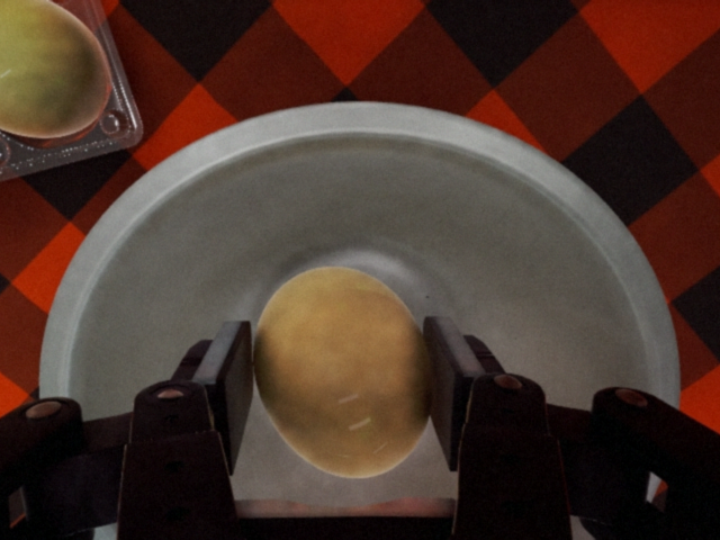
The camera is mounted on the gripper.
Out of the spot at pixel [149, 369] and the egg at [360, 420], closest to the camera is the egg at [360, 420].
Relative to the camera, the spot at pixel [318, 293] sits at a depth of 130mm.
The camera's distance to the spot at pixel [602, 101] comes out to 214mm.
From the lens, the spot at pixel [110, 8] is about 199mm away.
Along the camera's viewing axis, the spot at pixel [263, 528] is 65mm out.
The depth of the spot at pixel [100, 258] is 150mm.
